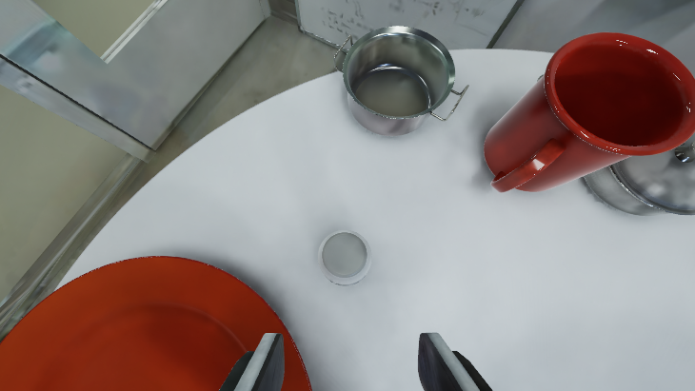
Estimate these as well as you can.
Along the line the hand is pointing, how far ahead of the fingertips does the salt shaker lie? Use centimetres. 3.9 cm
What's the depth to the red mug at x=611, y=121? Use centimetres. 17.6 cm
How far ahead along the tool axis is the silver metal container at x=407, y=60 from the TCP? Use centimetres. 16.8 cm
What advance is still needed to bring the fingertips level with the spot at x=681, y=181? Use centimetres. 8.9 cm
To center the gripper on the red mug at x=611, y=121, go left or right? Right
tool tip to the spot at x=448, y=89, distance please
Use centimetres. 21.6 cm
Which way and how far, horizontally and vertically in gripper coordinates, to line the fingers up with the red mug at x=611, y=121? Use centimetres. Right by 21.3 cm and up by 12.0 cm
